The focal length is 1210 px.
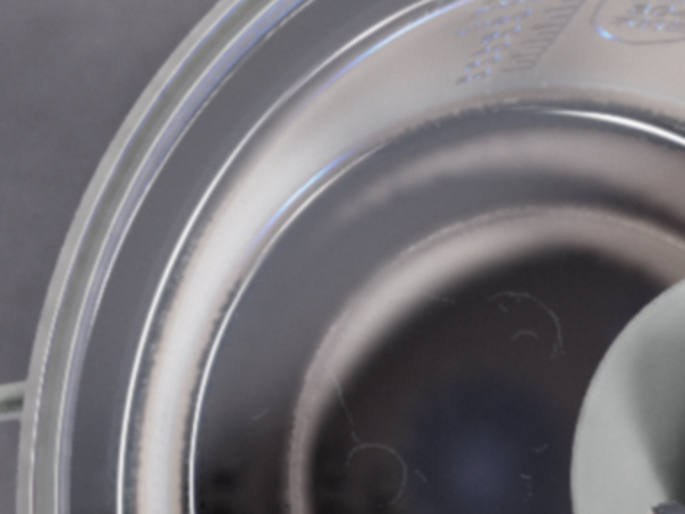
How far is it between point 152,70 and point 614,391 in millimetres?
206

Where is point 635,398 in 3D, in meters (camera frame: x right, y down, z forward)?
(0.042, 0.020, 0.178)

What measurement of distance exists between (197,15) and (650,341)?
209 mm

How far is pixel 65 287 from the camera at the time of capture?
19.3cm

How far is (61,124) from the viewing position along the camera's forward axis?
1.116 ft

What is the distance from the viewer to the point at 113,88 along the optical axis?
34.4 cm

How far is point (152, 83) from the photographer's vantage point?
0.659ft

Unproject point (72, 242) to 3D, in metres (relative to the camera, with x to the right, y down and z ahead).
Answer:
(-0.044, -0.002, 0.194)

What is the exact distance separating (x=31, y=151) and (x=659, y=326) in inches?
8.31

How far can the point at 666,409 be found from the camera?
0.581 feet

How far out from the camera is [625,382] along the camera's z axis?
0.178m

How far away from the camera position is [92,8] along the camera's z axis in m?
0.347

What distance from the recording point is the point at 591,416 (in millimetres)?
177

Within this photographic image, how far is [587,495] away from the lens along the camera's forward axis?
17.5 cm

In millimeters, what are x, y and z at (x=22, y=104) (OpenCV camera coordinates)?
(-92, -44, 340)

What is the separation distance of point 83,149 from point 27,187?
19 millimetres
